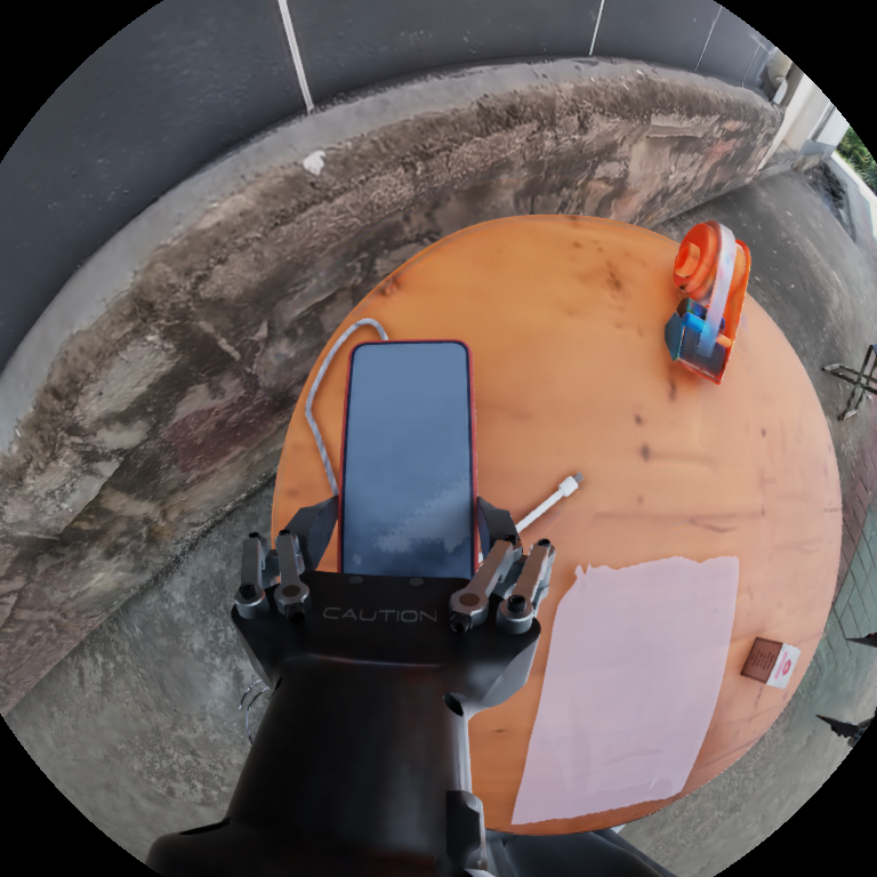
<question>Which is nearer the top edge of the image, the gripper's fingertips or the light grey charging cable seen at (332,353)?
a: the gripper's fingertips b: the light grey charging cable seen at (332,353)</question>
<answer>b</answer>
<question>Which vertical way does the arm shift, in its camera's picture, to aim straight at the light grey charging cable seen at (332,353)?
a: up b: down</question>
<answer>a</answer>
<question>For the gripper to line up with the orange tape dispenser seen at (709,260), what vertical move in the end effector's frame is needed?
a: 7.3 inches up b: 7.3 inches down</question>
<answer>a</answer>
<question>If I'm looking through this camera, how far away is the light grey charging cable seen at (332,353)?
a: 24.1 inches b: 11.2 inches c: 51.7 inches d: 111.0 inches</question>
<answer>b</answer>
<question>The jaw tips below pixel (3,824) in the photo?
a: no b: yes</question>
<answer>a</answer>
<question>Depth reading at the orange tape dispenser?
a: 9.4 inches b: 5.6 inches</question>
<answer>a</answer>
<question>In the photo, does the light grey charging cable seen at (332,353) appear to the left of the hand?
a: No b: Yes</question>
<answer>b</answer>
